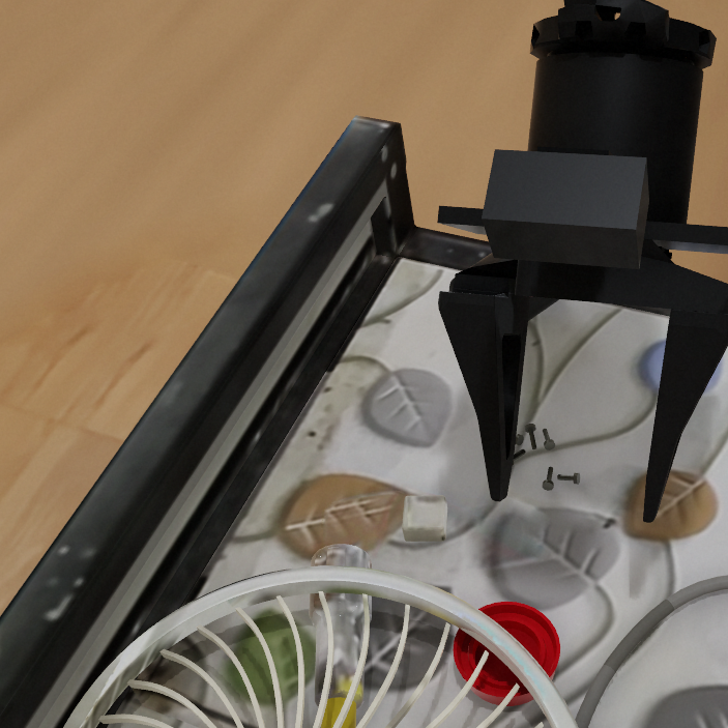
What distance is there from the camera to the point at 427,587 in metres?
0.453

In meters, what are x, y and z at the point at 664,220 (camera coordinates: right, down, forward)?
(0.099, -0.048, 0.415)

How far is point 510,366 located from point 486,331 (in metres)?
0.047

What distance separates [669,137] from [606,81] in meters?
0.028

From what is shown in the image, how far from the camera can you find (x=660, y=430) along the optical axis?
1.367ft

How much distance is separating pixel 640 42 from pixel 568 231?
0.096 metres

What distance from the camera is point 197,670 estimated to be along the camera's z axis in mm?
440

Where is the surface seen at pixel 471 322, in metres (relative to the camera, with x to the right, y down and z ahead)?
(0.036, -0.014, 0.420)

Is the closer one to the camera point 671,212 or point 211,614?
point 671,212

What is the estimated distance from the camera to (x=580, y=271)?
16.18 inches

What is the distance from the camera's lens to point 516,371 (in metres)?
0.462

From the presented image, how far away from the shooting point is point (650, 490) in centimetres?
42.7

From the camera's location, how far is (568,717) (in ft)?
1.373

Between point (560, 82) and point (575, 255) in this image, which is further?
point (560, 82)

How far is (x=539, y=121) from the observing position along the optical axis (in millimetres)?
427

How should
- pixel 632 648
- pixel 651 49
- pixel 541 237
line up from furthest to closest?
pixel 632 648
pixel 651 49
pixel 541 237

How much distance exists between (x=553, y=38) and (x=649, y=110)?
4.0 centimetres
